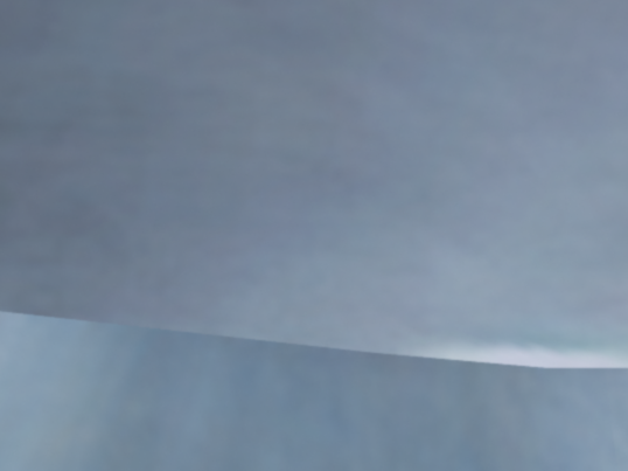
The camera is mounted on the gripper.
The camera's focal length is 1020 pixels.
- What's the depth of point (523,207) in this frame?
- 6.4 centimeters.
- Compute the depth of point (320,336) in camera coordinates.
- 7.4 centimeters.
- From this vantage point, how far off is point (591,320)?
- 7.0 centimeters.
- At what distance from the camera does point (293,22) appear?
- 5.6 centimeters.
- Which would the camera see as farther away: point (67,353) or point (243,37)?
- Point (67,353).
- Work out how far point (469,319) is from the camera's viewpoint.
- 7.2 centimeters.
- Say how far point (243,37) is from point (469,319).
- 2.7 centimeters.
- How far is point (67,353) located from point (293,22)?
- 9.7 centimeters.
